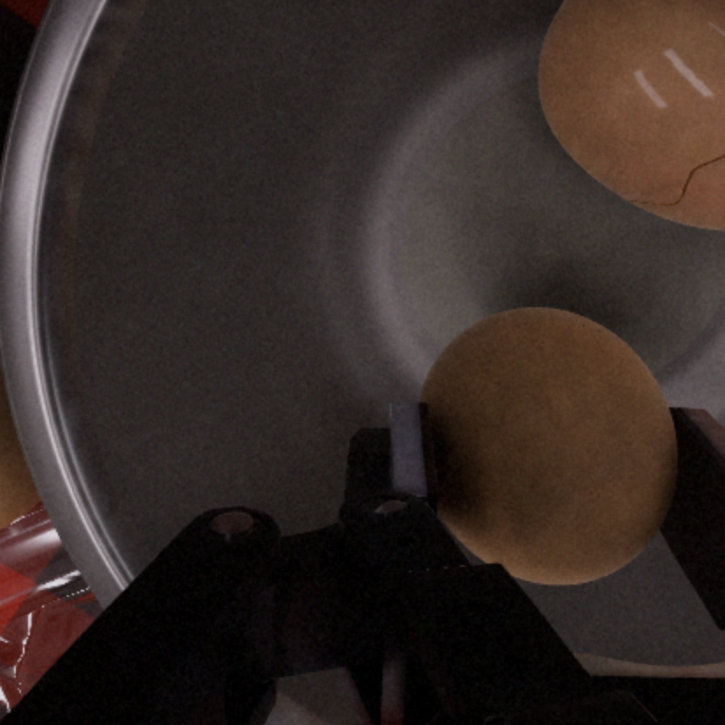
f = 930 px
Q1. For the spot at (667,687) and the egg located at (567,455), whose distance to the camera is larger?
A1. The egg located at (567,455).

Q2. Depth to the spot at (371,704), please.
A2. Roughly 0.113 meters.

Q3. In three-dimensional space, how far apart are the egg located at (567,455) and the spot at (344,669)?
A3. Roughly 0.044 meters.

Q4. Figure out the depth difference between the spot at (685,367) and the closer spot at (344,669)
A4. Roughly 0.098 meters.

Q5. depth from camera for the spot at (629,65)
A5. Roughly 0.157 meters.

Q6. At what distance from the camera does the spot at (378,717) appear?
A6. Roughly 0.111 meters.

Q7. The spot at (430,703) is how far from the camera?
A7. Roughly 0.098 meters.

